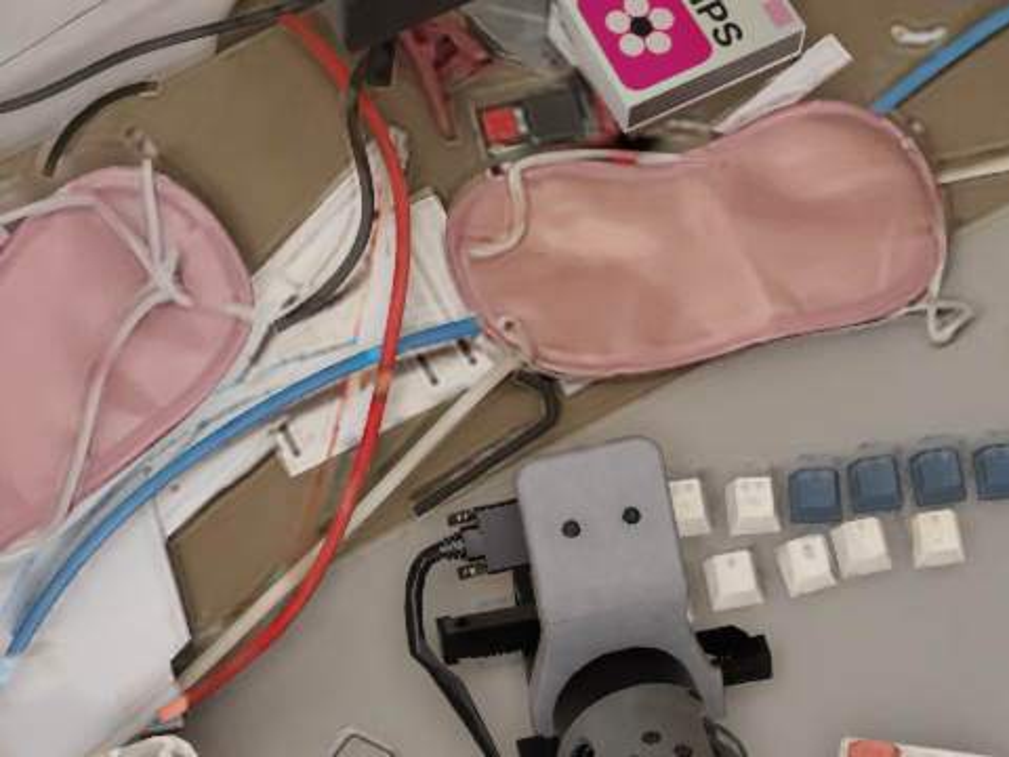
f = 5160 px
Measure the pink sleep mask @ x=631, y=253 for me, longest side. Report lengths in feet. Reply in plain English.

0.6 ft end to end.

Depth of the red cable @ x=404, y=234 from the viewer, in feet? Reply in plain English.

6.0 ft from the camera.

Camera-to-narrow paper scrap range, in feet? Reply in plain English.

6.1 ft, roughly.

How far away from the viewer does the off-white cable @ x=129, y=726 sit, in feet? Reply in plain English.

About 5.8 ft.

